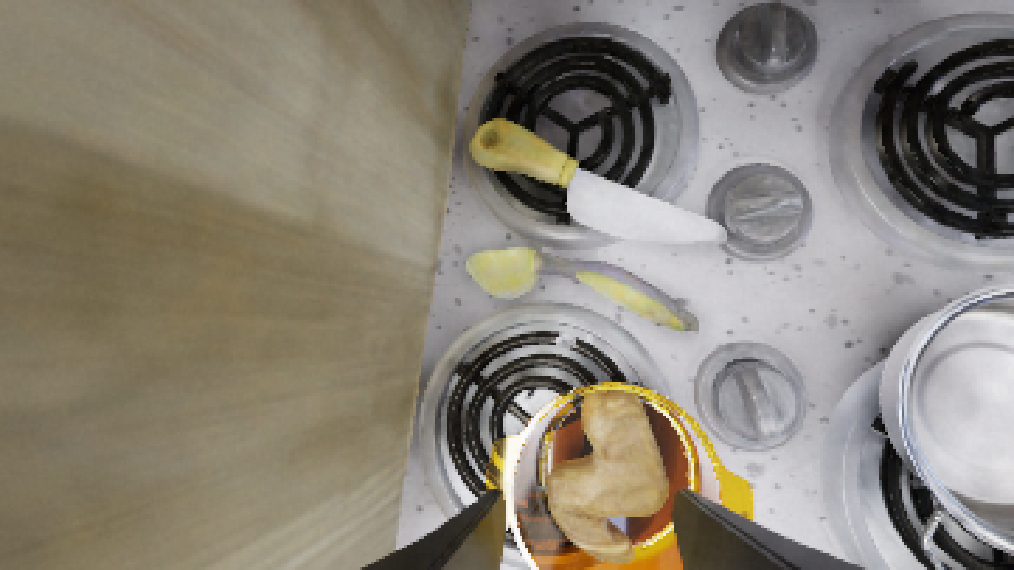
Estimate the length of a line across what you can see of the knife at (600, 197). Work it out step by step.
Actual size ≈ 12.4 cm
Opposite edges: (475, 136), (692, 243)
Size in pixels = √((692 - 475)² + (243 - 136)²) = 242 px
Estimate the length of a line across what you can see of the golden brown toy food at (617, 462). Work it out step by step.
Actual size ≈ 6.7 cm
Opposite edges: (578, 545), (643, 410)
Size in pixels = √((643 - 578)² + (545 - 410)²) = 150 px
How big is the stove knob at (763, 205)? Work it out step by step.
Actual size ≈ 3.7 cm
Opposite edges: (734, 235), (787, 182)
Size in pixels = √((787 - 734)² + (235 - 182)²) = 75 px
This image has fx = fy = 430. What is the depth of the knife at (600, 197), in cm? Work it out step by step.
Depth = focal length · actual size / size in pixels = 430 · 12.4 / 242 = 22.0 cm
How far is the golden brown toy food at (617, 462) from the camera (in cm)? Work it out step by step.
Depth = focal length · actual size / size in pixels = 430 · 6.7 / 150 = 19.2 cm
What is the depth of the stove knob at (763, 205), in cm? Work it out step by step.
Depth = focal length · actual size / size in pixels = 430 · 3.7 / 75 = 21.2 cm
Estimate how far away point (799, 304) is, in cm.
21.9
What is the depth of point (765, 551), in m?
0.061
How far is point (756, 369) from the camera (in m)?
0.207
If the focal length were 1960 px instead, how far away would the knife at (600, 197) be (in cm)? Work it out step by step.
Depth = focal length · actual size / size in pixels = 1960 · 12.4 / 242 = 100.4 cm
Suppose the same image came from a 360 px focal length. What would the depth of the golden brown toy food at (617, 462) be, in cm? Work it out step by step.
Depth = focal length · actual size / size in pixels = 360 · 6.7 / 150 = 16.1 cm
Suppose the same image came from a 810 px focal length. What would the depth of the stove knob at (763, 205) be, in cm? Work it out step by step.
Depth = focal length · actual size / size in pixels = 810 · 3.7 / 75 = 40.0 cm
